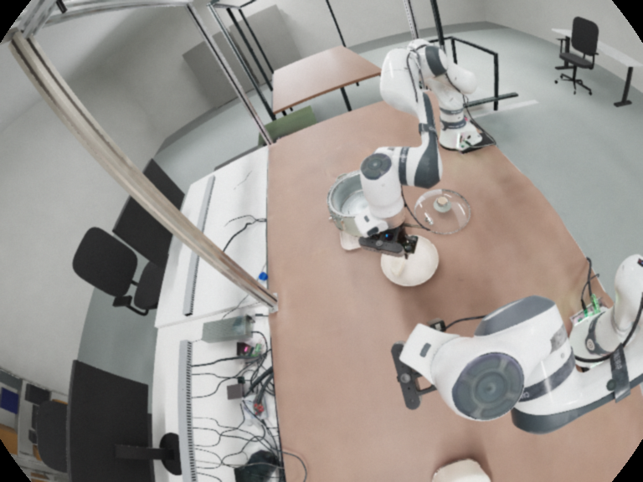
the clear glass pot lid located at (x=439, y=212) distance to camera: 89.5 cm.
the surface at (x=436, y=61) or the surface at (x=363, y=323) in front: The surface at (x=436, y=61).
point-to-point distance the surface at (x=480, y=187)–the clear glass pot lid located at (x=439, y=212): 25.1 cm.
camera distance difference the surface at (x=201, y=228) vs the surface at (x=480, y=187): 48.5 cm.
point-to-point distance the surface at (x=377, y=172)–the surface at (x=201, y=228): 120.9 cm.
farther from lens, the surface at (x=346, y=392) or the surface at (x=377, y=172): The surface at (x=346, y=392).
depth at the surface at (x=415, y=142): 121.1 cm.
